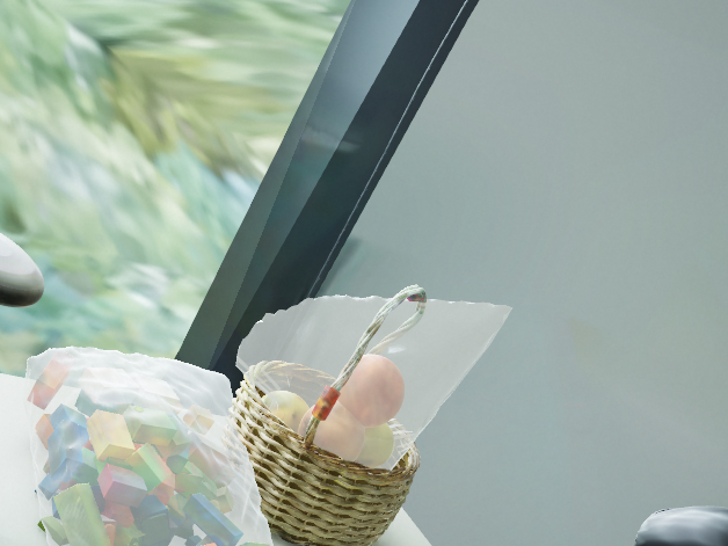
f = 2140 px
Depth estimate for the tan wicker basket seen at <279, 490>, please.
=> approximately 2.15 metres
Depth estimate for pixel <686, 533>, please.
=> approximately 1.32 metres
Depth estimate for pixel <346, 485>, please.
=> approximately 2.16 metres
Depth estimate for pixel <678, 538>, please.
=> approximately 1.32 metres
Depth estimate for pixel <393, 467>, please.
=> approximately 2.30 metres
